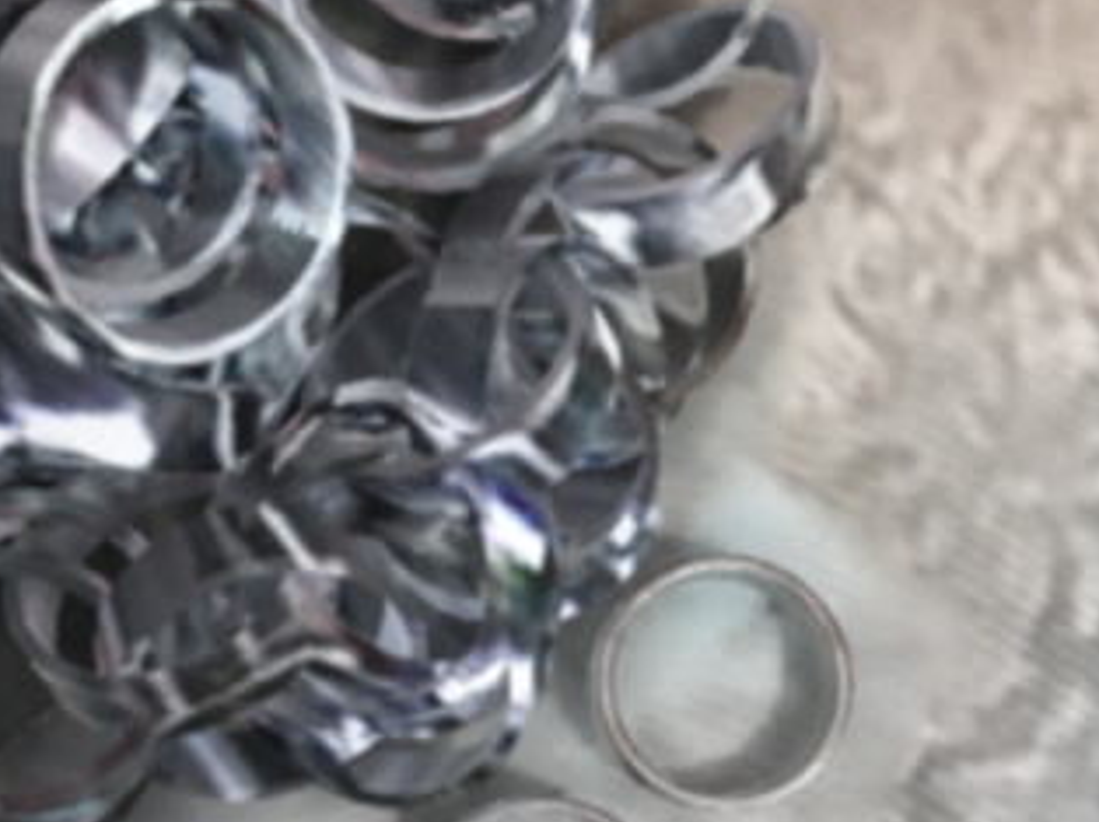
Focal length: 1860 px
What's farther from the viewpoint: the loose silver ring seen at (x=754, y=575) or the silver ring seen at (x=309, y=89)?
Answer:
loose silver ring
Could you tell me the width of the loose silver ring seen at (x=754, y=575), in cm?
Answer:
3.8
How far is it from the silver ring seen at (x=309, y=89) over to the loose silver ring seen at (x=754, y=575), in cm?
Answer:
9.8
